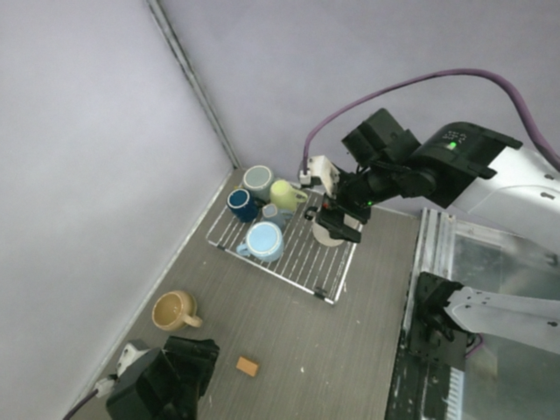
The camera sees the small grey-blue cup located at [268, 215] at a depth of 57.6 centimeters.
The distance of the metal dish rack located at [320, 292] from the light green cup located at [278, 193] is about 28.7 centimeters.
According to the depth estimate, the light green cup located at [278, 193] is 58.8 centimeters from the camera.
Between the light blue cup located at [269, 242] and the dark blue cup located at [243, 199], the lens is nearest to the light blue cup.
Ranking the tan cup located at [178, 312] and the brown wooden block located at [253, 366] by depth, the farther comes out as the tan cup.
